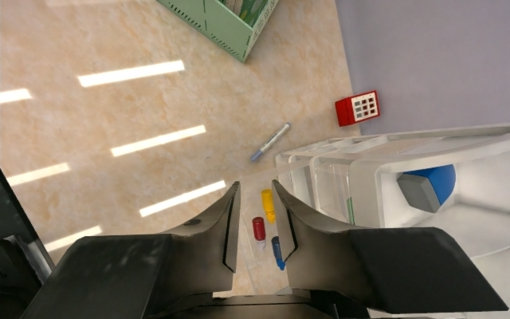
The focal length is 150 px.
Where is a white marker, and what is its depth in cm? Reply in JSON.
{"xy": [268, 145], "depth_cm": 32.5}
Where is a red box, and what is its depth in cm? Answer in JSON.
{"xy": [349, 112], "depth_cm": 34.9}
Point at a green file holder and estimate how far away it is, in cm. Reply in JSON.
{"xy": [221, 25], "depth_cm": 24.4}
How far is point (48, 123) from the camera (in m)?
0.240
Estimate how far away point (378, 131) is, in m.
0.402
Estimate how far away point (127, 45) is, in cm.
26.0
